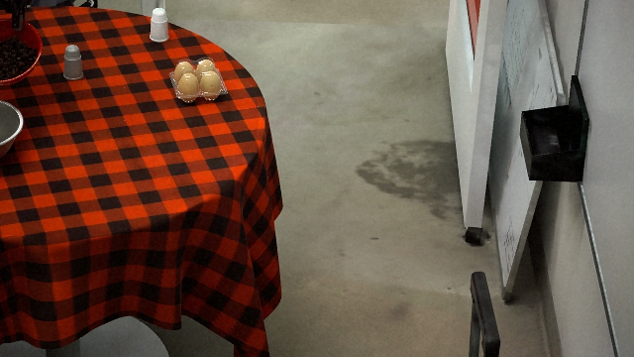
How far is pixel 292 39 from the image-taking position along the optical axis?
5.498m

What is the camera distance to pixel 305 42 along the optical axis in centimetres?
548.7

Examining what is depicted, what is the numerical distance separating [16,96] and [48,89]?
71 mm

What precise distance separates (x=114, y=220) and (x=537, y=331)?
1357mm

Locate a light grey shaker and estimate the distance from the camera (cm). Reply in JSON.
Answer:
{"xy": [77, 73], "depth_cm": 385.3}

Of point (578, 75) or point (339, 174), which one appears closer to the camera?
point (578, 75)

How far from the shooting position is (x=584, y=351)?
3.882 metres

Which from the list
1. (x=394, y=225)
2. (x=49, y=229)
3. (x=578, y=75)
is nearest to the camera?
(x=49, y=229)

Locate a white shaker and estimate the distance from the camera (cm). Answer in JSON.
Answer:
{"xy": [155, 35], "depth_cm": 399.9}

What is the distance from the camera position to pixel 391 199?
4.815m

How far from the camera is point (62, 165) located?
359.1cm

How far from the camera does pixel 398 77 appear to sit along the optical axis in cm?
533.6

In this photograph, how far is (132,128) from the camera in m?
3.713

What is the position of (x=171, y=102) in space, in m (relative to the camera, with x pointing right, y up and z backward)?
(-0.311, 0.162, -3.801)

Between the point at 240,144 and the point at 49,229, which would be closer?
the point at 49,229

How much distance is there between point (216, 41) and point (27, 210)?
6.841ft

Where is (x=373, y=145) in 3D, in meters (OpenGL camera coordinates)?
(0.161, 0.094, -5.031)

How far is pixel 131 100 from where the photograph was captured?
3.801 meters

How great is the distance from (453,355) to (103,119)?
3.626 ft
